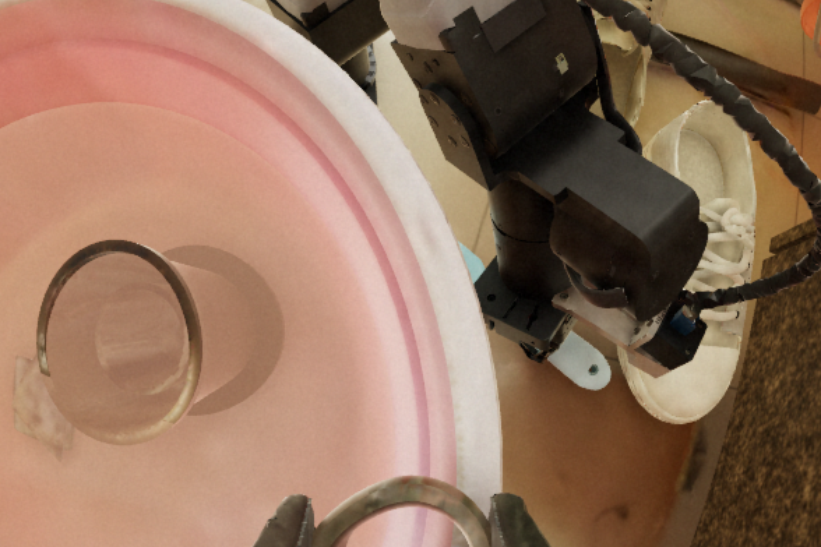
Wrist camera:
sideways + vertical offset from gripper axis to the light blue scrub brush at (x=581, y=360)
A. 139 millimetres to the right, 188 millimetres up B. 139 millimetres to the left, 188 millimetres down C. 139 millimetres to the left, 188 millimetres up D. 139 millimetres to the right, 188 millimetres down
D
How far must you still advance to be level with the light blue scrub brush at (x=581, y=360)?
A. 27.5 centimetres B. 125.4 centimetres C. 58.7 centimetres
A
